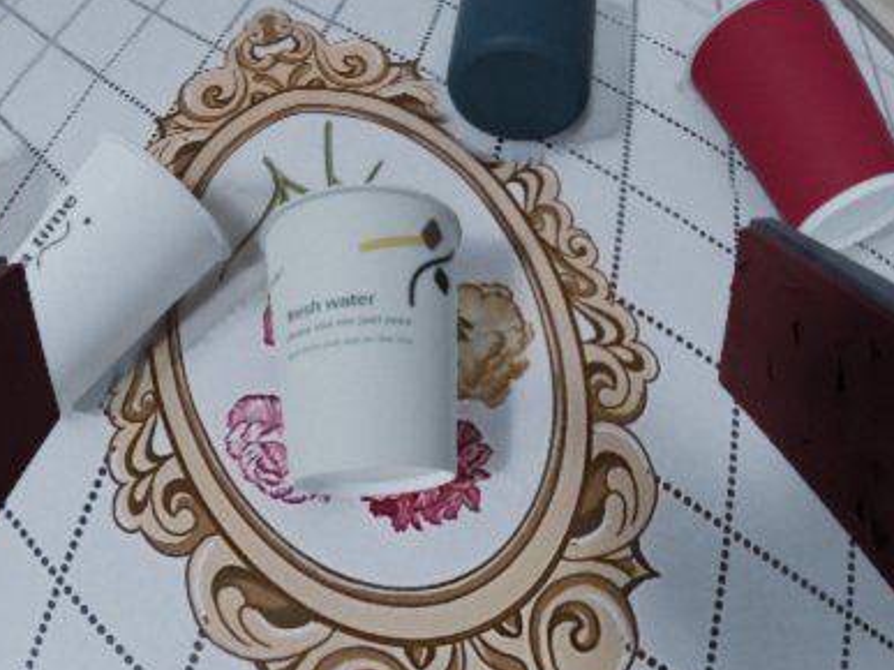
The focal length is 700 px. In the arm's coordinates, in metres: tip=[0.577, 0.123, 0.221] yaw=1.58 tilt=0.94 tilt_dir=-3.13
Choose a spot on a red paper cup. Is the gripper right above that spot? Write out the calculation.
Red paper cup: at (781, 95)
Spot straight below the gripper: (395, 569)
Offset right in the image ≈ 0.178 m
Offset up in the image ≈ 0.163 m
Image right, in the arm's axes = (cos(yaw), sin(yaw)) = (cos(1.58), sin(1.58)) = (-0.009, 1.000)
Image up, in the arm's axes = (-sin(yaw), cos(yaw)) = (-1.000, -0.009)
Move = offset right · image right + offset up · image up = 0.178 · (-0.009, 1.000) + 0.163 · (-1.000, -0.009) = (-0.165, 0.177) m
Goal = tip + move = (0.577, 0.123) + (-0.165, 0.177) = (0.412, 0.300) m
Length of the move = √((-0.165)² + 0.177²) = 0.242 m
Lined up (within 0.02 m)? 0.242 ≥ 0.02, so no
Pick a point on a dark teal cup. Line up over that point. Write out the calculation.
Dark teal cup: at (525, 19)
Spot straight below the gripper: (395, 569)
Offset right in the image ≈ 0.067 m
Offset up in the image ≈ 0.201 m
Image right, in the arm's axes = (cos(yaw), sin(yaw)) = (cos(1.58), sin(1.58)) = (-0.009, 1.000)
Image up, in the arm's axes = (-sin(yaw), cos(yaw)) = (-1.000, -0.009)
Move = offset right · image right + offset up · image up = 0.067 · (-0.009, 1.000) + 0.201 · (-1.000, -0.009) = (-0.202, 0.065) m
Goal = tip + move = (0.577, 0.123) + (-0.202, 0.065) = (0.375, 0.188) m
Length of the move = √((-0.202)² + 0.065²) = 0.212 m
Lined up before the move (within 0.02 m)? 0.212 ≥ 0.02, so no
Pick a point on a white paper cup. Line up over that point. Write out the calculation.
White paper cup: at (400, 246)
Spot straight below the gripper: (395, 569)
Offset right in the image ≈ 0.008 m
Offset up in the image ≈ 0.088 m
Image right, in the arm's axes = (cos(yaw), sin(yaw)) = (cos(1.58), sin(1.58)) = (-0.009, 1.000)
Image up, in the arm's axes = (-sin(yaw), cos(yaw)) = (-1.000, -0.009)
Move = offset right · image right + offset up · image up = 0.008 · (-0.009, 1.000) + 0.088 · (-1.000, -0.009) = (-0.088, 0.007) m
Goal = tip + move = (0.577, 0.123) + (-0.088, 0.007) = (0.489, 0.130) m
Length of the move = √((-0.088)² + 0.007²) = 0.088 m
Lined up before the move (within 0.02 m)? 0.088 ≥ 0.02, so no
